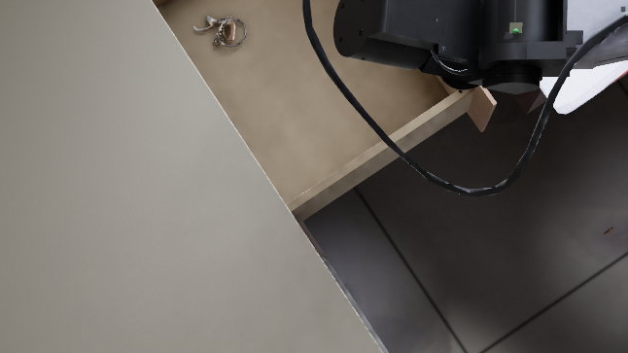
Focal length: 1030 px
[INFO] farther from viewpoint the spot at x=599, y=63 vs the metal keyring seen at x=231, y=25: The metal keyring seen at x=231, y=25
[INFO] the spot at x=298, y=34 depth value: 1.130 metres
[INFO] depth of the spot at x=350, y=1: 0.769 metres
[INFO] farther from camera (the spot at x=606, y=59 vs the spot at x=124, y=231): The spot at x=124, y=231
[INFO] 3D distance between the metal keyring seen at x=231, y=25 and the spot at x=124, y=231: 0.313 metres
